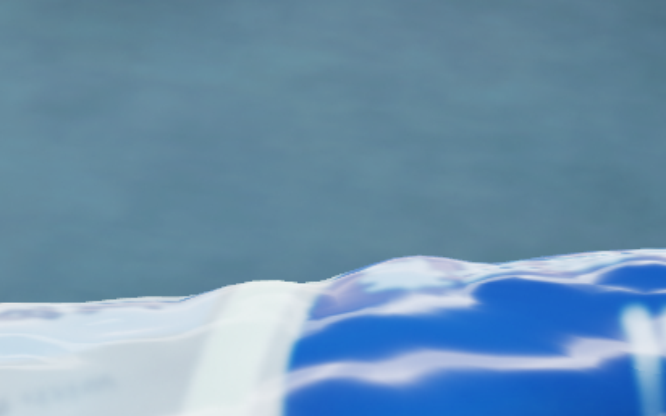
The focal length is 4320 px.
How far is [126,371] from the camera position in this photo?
0.490 metres

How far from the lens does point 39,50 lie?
2.036ft

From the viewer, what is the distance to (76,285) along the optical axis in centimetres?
55.9

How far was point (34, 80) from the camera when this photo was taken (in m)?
0.612

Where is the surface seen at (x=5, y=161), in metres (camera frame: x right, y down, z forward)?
(-0.045, -0.006, 0.589)

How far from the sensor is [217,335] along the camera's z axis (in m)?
0.494

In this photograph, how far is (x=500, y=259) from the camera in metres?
0.573

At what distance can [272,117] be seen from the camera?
606mm

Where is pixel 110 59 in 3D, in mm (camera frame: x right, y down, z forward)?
(-32, -21, 620)

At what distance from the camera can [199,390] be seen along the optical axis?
488 millimetres

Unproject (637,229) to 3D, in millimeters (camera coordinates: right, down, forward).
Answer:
(41, 3, 583)

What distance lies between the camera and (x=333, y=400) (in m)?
0.488
